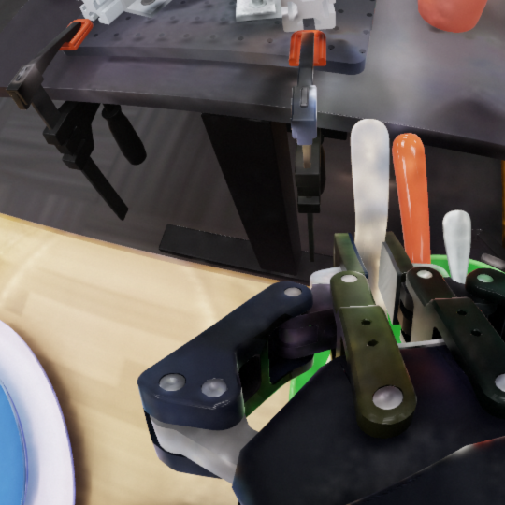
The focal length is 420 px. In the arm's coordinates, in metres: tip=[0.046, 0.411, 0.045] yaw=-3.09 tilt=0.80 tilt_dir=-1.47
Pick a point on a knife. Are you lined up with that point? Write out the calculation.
Knife: pixel (410, 193)
Going straight down, the gripper lands at: (352, 291)
Error right in the picture: about 0.032 m
Error up in the picture: about 0.041 m
Picture right, in the arm's axes = (cos(yaw), sin(yaw)) = (cos(-3.09), sin(-3.09)) = (-0.999, -0.052)
Picture up, in the arm's axes = (-sin(yaw), cos(yaw)) = (0.052, -0.999)
Move = error right * picture right + error up * picture up = 0.032 * (-0.999, -0.052) + 0.041 * (0.052, -0.999) = (-0.030, -0.043) m
Target = tip + move = (0.046, 0.411) + (-0.030, -0.043) = (0.016, 0.368) m
Length of the move = sqrt((-0.030)^2 + (-0.043)^2) = 0.052 m
Lined up (within 0.02 m)? 0.052 >= 0.02, so no
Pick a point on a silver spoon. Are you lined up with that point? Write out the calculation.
Silver spoon: pixel (458, 252)
Going straight down, the gripper lands at: (352, 291)
Error right in the picture: about 0.061 m
Error up in the picture: about 0.016 m
Picture right, in the arm's axes = (cos(yaw), sin(yaw)) = (cos(-3.09), sin(-3.09)) = (-0.999, -0.052)
Picture up, in the arm's axes = (-sin(yaw), cos(yaw)) = (0.052, -0.999)
Move = error right * picture right + error up * picture up = 0.061 * (-0.999, -0.052) + 0.016 * (0.052, -0.999) = (-0.060, -0.019) m
Target = tip + move = (0.046, 0.411) + (-0.060, -0.019) = (-0.014, 0.392) m
Length of the move = sqrt((-0.060)^2 + (-0.019)^2) = 0.063 m
Lined up (within 0.02 m)? 0.063 >= 0.02, so no
